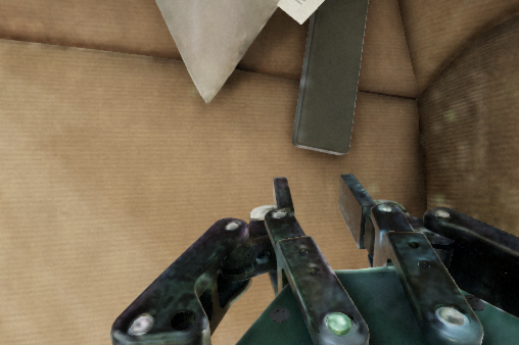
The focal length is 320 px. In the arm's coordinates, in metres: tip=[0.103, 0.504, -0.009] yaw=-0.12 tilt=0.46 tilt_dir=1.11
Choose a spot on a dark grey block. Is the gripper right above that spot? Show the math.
Dark grey block: pixel (321, 98)
Where the gripper would land: (282, 191)
Gap right in the picture: about 0.029 m
Gap up in the picture: about 0.067 m
Picture right, in the arm's axes = (cos(yaw), sin(yaw)) = (cos(-0.12), sin(-0.12)) = (0.993, -0.120)
Picture up, in the arm's axes = (-sin(yaw), cos(yaw)) = (0.120, 0.993)
Move = gap right * picture right + gap up * picture up = 0.029 * (0.993, -0.120) + 0.067 * (0.120, 0.993) = (0.037, 0.063) m
Goal = tip + move = (0.103, 0.504) + (0.037, 0.063) = (0.140, 0.567) m
Distance to move = sqrt(0.037^2 + 0.063^2) = 0.073 m
Lined up (within 0.02 m)? 0.073 >= 0.02, so no
